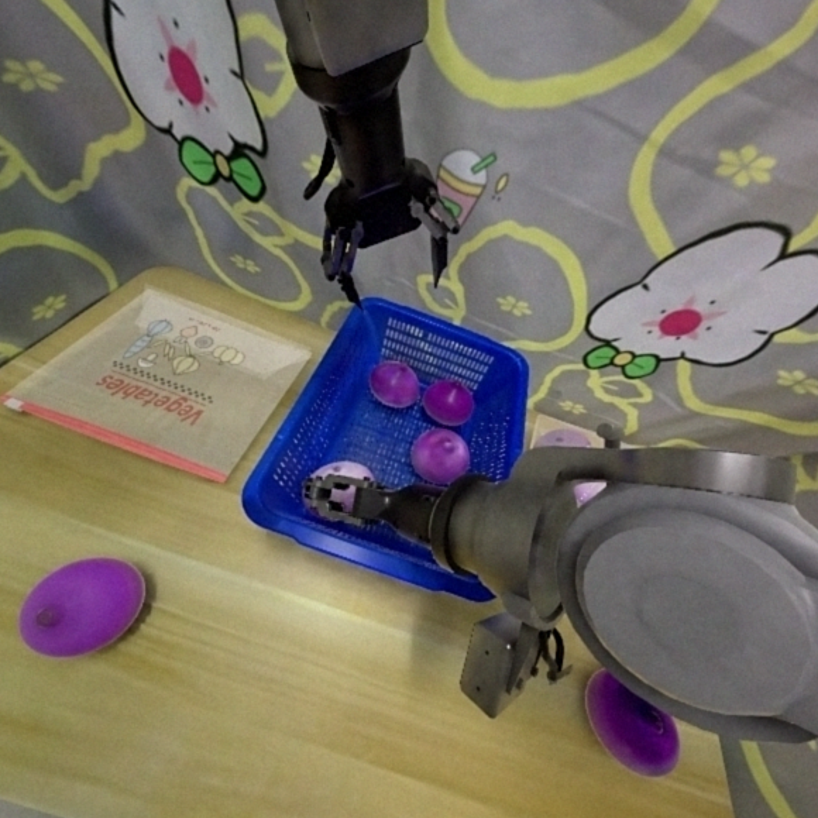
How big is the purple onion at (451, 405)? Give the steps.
Actual span ≈ 7.5 cm
Edges: (431, 385), (466, 420)
Span in the image = sqrt((466 - 431)^2 + (420 - 385)^2) = 49 px
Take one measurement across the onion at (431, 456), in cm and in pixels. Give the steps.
Actual span ≈ 7.9 cm
Edges: (410, 456), (469, 456)
Span in the image = 469 - 410 = 59 px
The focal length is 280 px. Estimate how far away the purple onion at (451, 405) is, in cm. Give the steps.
Depth = focal length * actual span / span in the image = 280 * 7.5 / 49 = 42.9 cm
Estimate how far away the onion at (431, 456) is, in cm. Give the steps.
Depth = focal length * actual span / span in the image = 280 * 7.9 / 59 = 37.5 cm
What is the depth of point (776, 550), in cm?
9.1
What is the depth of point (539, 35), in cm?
22.1
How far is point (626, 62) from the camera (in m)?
0.22
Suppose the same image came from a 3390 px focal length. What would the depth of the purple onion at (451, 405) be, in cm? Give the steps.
Depth = focal length * actual span / span in the image = 3390 * 7.5 / 49 = 518.9 cm
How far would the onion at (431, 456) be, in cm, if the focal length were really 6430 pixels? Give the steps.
Depth = focal length * actual span / span in the image = 6430 * 7.9 / 59 = 861.0 cm
